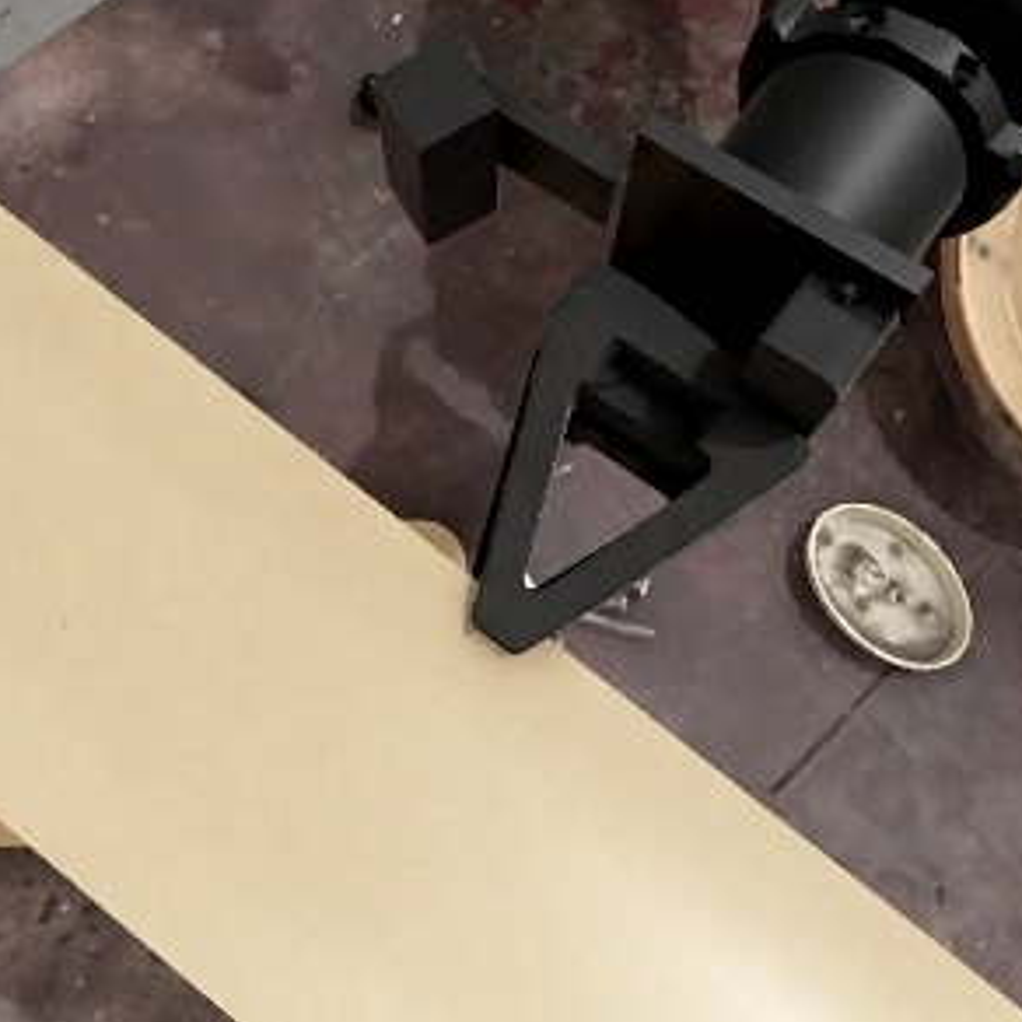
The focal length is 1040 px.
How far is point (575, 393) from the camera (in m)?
0.24
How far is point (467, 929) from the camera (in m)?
0.23
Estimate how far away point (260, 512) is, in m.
0.26
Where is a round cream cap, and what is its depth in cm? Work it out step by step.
Pixel: (901, 579)
Edges: (819, 518), (958, 657)
Size in pixels = sqrt((958 - 819)^2 + (657 - 518)^2) = 197 px
Physical size: about 8.8 cm
Depth = focal length * physical size / size in pixels = 1040 * 8.8 / 197 = 46.5 cm
